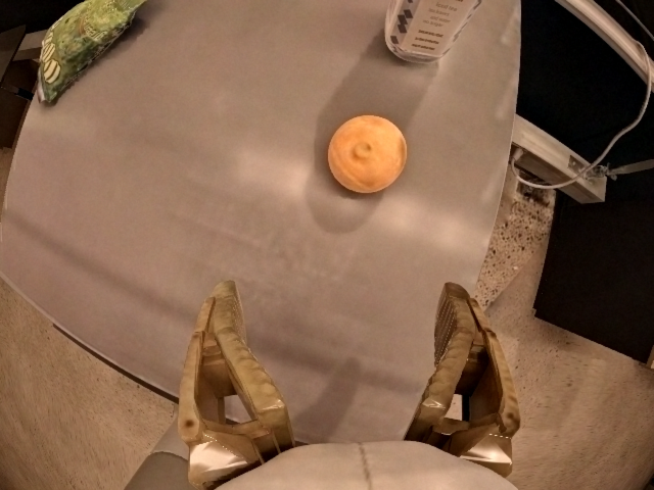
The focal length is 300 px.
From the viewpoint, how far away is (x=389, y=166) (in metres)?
0.187

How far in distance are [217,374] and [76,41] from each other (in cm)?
38.8

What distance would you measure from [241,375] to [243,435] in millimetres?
19

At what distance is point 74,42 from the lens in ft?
0.629

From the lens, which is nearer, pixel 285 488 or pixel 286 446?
pixel 285 488

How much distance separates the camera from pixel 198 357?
0.091 metres

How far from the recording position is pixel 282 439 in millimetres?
81

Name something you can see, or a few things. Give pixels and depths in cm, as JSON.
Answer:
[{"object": "green chip bag", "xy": [76, 54], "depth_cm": 20.1}, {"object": "orange", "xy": [372, 142], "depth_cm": 17.9}]

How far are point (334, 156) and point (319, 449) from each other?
0.575 ft

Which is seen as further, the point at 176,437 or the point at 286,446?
the point at 176,437

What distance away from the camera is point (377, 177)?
19.0cm

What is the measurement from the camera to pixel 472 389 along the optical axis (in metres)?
0.103

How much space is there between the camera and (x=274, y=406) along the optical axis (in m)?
0.072

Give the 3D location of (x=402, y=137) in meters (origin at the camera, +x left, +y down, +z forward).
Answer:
(-0.052, -0.074, 0.190)

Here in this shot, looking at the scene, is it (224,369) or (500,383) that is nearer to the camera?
(500,383)

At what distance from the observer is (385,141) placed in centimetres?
17.9

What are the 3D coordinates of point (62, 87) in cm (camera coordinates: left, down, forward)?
(32.7, -19.5, 22.3)

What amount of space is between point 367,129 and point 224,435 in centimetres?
17.9
